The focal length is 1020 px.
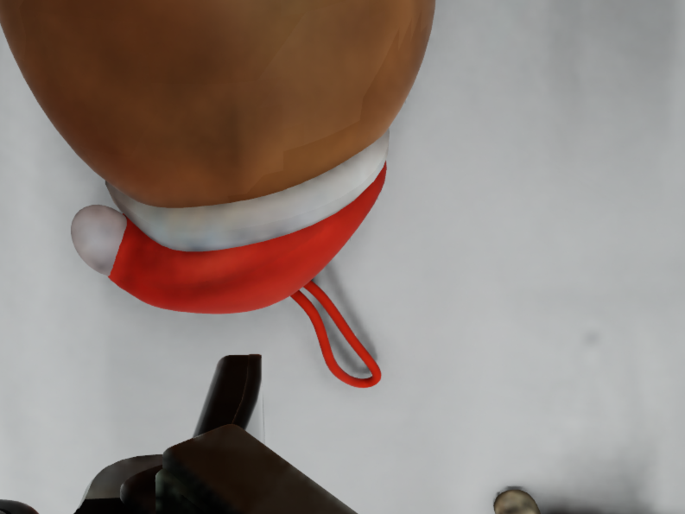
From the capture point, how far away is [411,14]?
221 millimetres

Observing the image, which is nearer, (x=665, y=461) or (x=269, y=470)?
(x=269, y=470)

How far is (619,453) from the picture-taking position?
0.317 meters

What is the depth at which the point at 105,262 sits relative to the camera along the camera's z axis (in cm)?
25.0

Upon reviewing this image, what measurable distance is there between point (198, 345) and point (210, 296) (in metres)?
0.070

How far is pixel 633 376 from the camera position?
1.014 feet

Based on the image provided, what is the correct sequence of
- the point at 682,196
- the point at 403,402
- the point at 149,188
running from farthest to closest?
the point at 403,402, the point at 682,196, the point at 149,188

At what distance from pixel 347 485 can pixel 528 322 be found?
78 millimetres

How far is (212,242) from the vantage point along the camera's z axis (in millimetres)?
230

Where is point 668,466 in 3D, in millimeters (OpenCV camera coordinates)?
(102, 66, 318)

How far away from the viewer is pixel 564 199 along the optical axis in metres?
0.293

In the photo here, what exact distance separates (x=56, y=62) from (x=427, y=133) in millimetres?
115

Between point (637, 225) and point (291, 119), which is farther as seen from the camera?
point (637, 225)

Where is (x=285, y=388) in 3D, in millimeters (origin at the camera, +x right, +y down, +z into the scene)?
(-17, 40, 314)

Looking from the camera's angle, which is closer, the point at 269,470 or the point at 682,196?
the point at 269,470

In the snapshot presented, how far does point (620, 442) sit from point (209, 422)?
0.218 m

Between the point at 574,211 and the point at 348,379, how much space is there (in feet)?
0.268

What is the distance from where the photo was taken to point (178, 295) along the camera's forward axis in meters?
0.244

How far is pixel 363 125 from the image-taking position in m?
0.225

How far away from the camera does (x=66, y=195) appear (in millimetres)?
297

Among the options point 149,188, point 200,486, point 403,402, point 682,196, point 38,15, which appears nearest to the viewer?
point 200,486

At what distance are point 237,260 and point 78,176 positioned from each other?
83mm

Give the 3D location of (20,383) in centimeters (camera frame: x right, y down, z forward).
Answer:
(-9.9, 3.9, 31.6)
